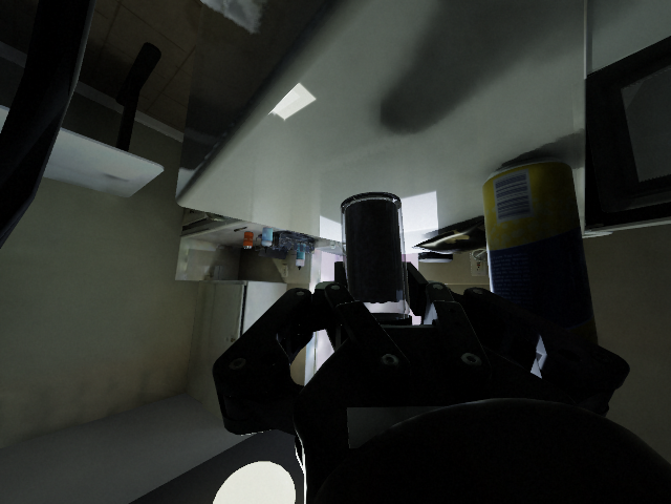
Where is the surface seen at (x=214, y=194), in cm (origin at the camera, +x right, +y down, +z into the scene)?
(-13.2, -6.2, 25.6)

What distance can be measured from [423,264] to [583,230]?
99.9cm

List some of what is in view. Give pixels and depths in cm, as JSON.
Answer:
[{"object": "small jar", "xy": [368, 222], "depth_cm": 14.3}]

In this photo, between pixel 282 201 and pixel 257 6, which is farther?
pixel 282 201

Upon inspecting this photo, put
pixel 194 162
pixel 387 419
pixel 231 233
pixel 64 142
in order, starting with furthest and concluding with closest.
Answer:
1. pixel 231 233
2. pixel 64 142
3. pixel 194 162
4. pixel 387 419

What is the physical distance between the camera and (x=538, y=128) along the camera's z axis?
0.471 ft

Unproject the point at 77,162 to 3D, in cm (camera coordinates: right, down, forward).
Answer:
(-132.8, -46.1, 120.2)

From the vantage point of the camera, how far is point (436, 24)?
89 millimetres

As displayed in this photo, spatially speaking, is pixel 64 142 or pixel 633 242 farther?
pixel 64 142

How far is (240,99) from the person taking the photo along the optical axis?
14.9cm

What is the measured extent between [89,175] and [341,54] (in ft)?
6.322

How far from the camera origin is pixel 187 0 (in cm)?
111.4

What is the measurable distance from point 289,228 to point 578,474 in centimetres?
38.2

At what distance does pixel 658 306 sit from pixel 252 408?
1.440 m

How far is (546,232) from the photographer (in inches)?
6.25

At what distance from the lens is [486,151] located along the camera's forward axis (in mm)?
168

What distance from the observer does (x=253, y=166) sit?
0.640 ft

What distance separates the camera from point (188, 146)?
270 mm
